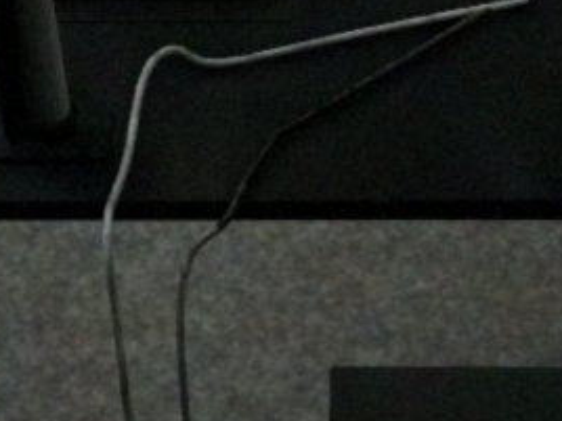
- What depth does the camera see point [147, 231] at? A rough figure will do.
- 3.3 meters.
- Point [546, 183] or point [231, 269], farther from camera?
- Point [231, 269].
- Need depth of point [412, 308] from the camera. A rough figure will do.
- 3.2 meters.
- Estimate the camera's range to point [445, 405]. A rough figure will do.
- 2.9 meters.
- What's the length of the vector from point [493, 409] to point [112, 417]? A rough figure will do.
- 0.4 meters.
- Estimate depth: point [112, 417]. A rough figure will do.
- 3.1 meters.
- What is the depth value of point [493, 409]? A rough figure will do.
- 2.9 meters.
